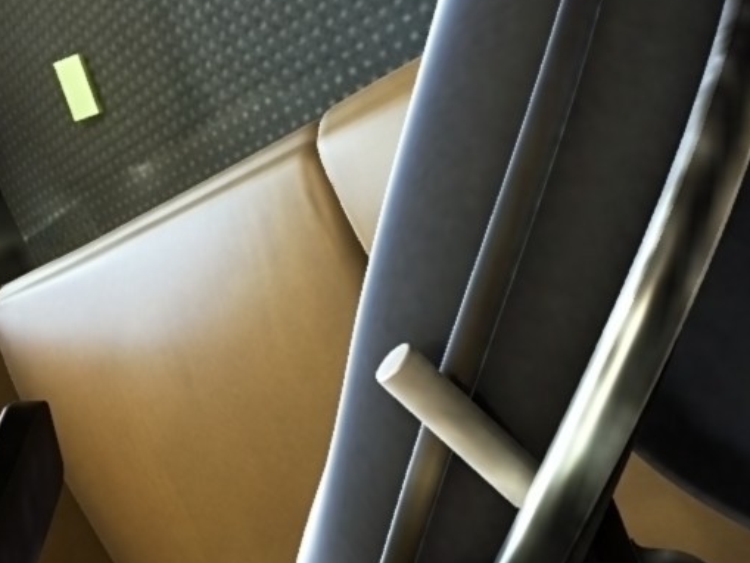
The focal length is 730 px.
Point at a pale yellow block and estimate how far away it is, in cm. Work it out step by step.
Position in the image: (74, 84)
Opposite edges: (67, 57), (89, 116)
Size in the image = sqrt((89 - 67)^2 + (116 - 57)^2) = 63 px
True size ≈ 11.5 cm
Depth = focal length * true size / size in the image = 730 * 11.5 / 63 = 133.3 cm
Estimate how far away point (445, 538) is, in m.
0.10
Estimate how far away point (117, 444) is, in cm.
72.3
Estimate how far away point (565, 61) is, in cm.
10.2
